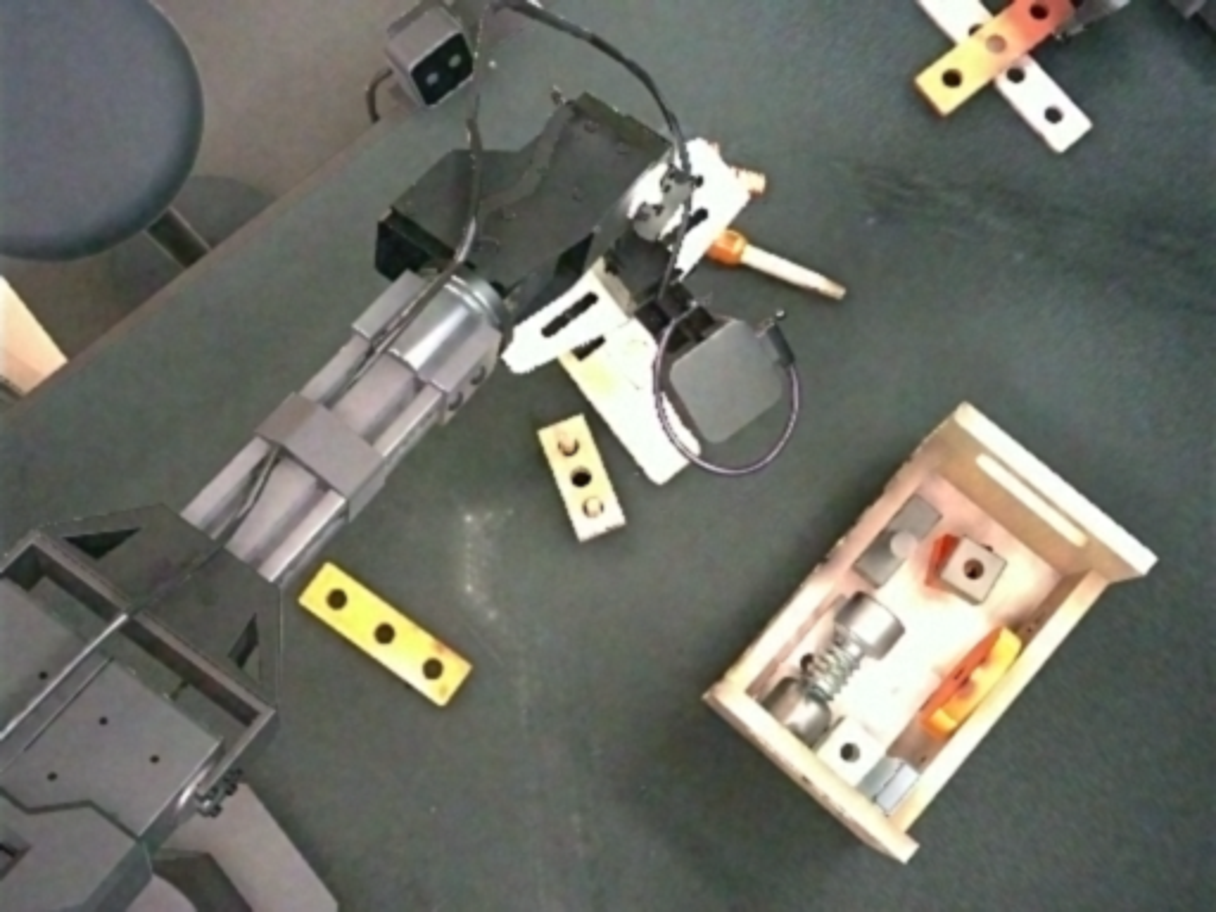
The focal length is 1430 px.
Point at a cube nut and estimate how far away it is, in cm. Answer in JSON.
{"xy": [955, 568], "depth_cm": 79.5}
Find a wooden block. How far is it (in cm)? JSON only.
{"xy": [568, 464], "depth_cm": 85.0}
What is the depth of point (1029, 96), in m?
0.90
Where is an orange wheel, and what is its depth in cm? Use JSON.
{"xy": [972, 682], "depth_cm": 76.1}
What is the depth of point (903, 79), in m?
0.91
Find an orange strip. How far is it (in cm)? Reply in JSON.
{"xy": [1017, 22], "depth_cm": 89.9}
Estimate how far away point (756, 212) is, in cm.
90.0
